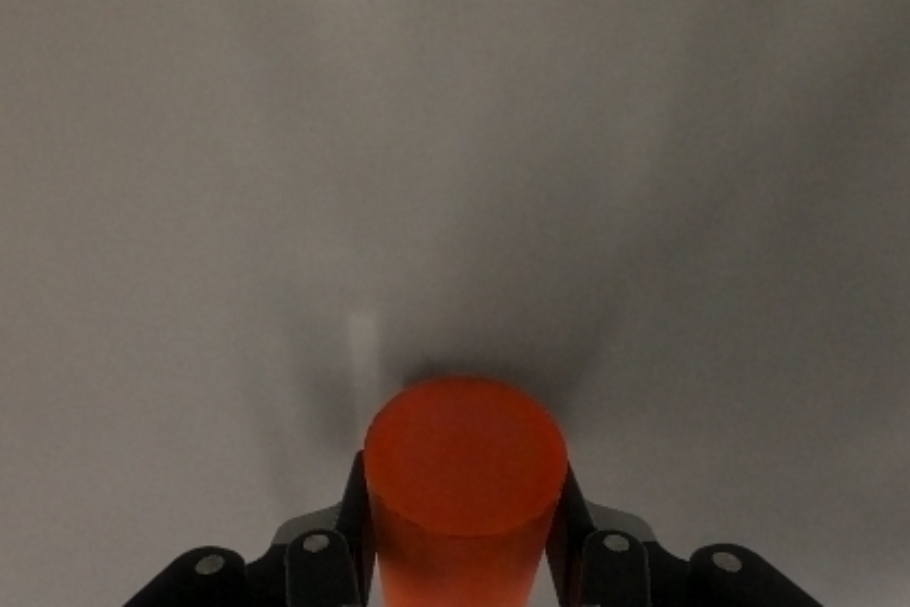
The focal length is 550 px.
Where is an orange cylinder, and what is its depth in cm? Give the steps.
Position in the image: (426, 477)
Edge pixels: (369, 494), (543, 548)
Span in the image = sqrt((543 - 369)^2 + (548 - 494)^2) = 182 px
True span: about 4.2 cm
Depth = focal length * true span / span in the image = 550 * 4.2 / 182 = 12.7 cm
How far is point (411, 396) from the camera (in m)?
0.133
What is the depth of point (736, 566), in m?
0.098
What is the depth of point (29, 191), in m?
0.119
